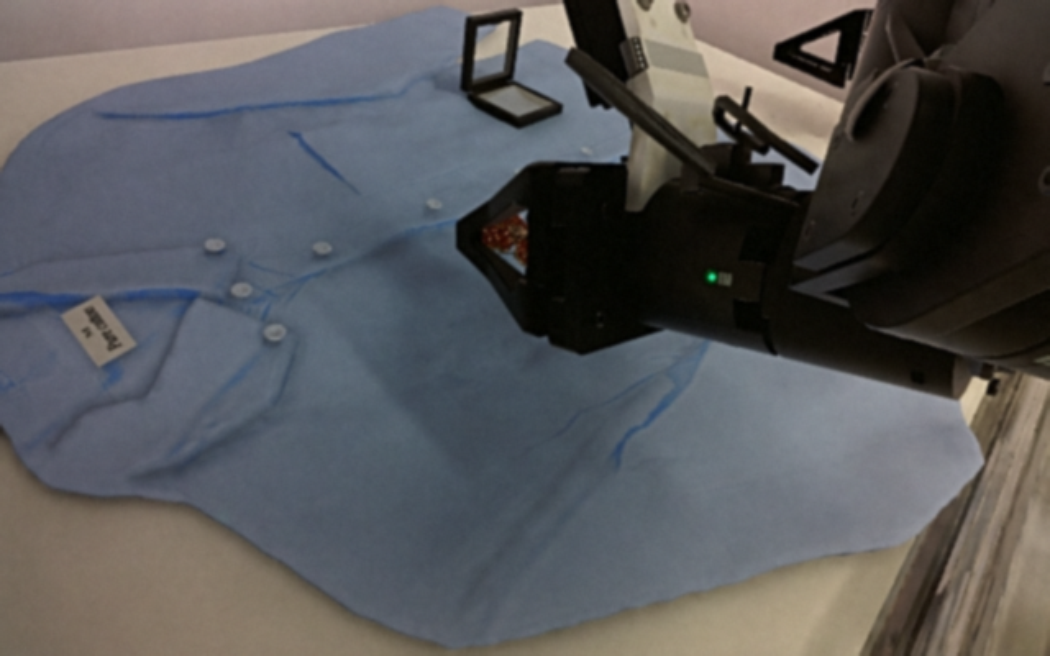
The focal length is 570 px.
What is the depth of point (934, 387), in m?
0.154
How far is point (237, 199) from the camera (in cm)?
38.3
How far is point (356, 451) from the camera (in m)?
0.267
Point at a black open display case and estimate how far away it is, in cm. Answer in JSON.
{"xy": [486, 68], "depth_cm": 56.1}
